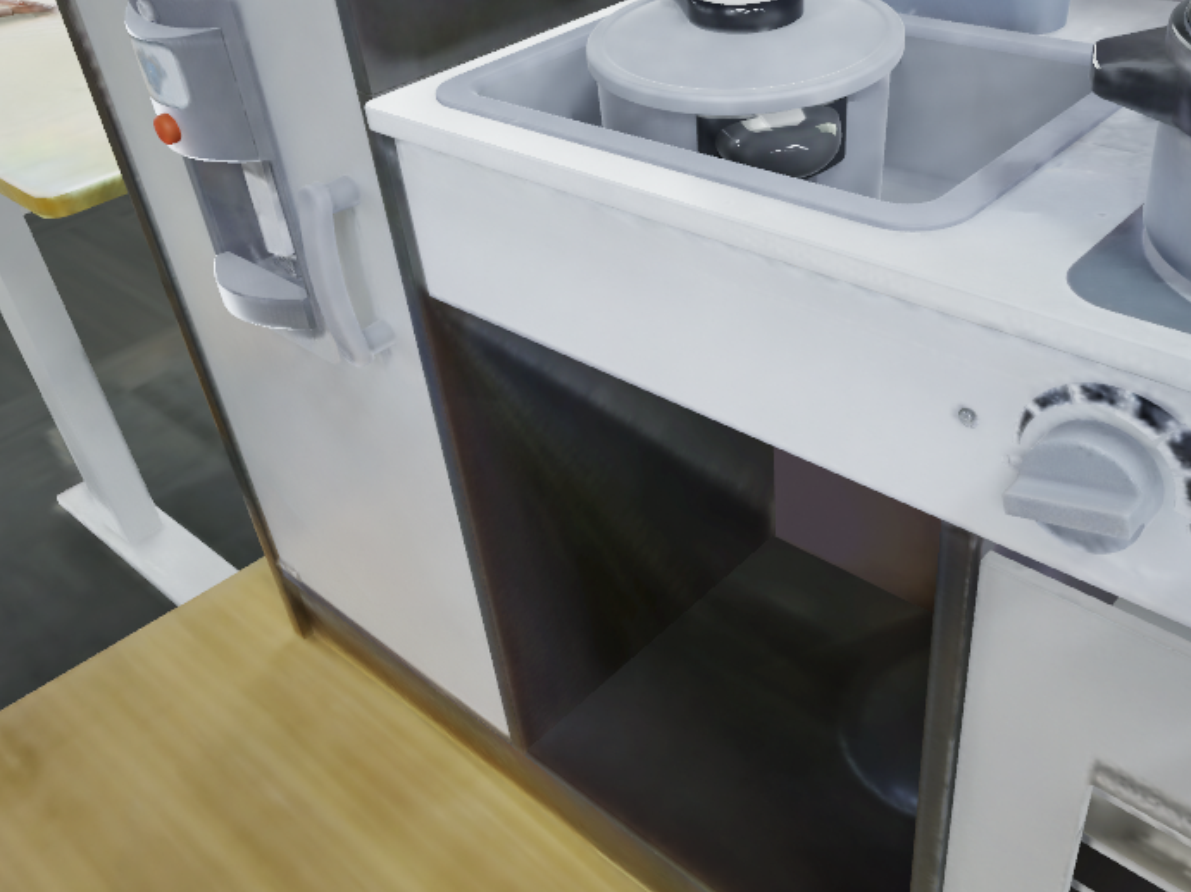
Quick check: width of the hob knob at (1102, 508)?
Answer: ~3.9 cm
What distance is the fridge door at (276, 241) from the camera at?
Answer: ~65.7 cm
Roughly how far is the hob knob at (1102, 508) from the sink basin at (962, 150) in the actual scene?
Answer: ~24.5 cm
